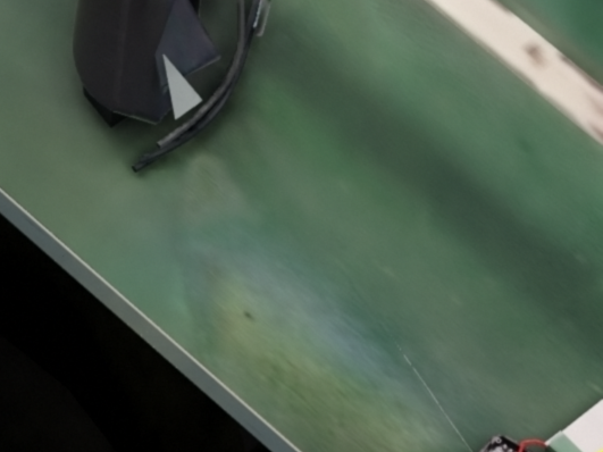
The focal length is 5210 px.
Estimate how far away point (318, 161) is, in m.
4.402
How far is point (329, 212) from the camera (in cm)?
437.4
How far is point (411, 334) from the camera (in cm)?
431.0
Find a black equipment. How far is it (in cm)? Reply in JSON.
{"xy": [133, 41], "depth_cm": 436.2}
